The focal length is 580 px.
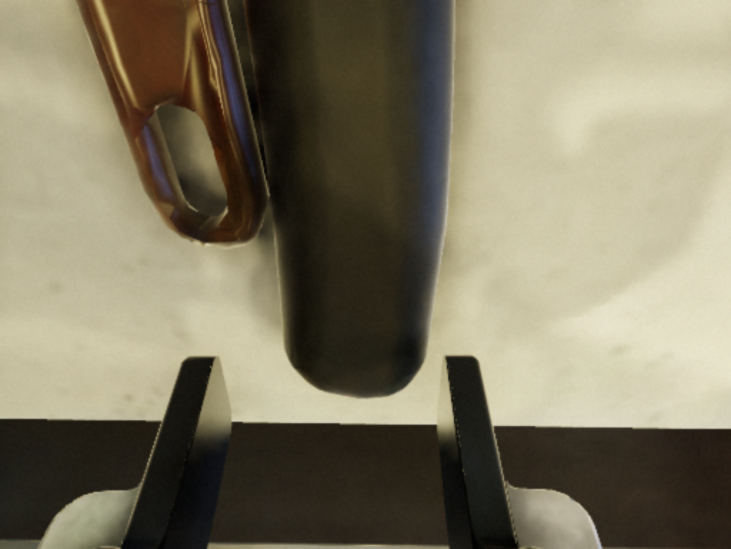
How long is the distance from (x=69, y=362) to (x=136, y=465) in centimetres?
21.6

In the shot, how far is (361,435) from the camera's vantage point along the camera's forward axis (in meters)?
0.34

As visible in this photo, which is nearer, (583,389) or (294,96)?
(294,96)

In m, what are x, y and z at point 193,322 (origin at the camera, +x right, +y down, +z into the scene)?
(-0.038, 0.010, 0.127)

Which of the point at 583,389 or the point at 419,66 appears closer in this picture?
the point at 419,66

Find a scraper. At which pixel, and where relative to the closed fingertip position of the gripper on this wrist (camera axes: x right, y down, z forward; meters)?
(163, 55), offset (-0.023, -0.053, -0.035)

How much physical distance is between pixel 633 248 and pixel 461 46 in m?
0.05

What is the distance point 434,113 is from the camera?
0.08 metres

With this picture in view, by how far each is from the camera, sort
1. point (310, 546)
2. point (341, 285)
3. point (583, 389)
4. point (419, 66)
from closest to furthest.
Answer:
point (419, 66) → point (341, 285) → point (583, 389) → point (310, 546)

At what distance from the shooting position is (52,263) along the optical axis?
0.12m

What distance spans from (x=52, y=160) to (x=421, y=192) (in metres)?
0.07

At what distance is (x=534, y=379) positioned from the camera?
0.14 metres

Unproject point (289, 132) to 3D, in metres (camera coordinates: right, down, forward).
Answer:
(-0.011, -0.020, 0.082)

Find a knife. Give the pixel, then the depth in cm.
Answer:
[379,90], 7.7 cm

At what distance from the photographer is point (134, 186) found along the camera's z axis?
10.5 cm

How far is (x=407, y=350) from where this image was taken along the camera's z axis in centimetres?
10.9

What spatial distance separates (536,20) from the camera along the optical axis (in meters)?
0.09

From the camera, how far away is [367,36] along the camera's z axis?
2.86 inches
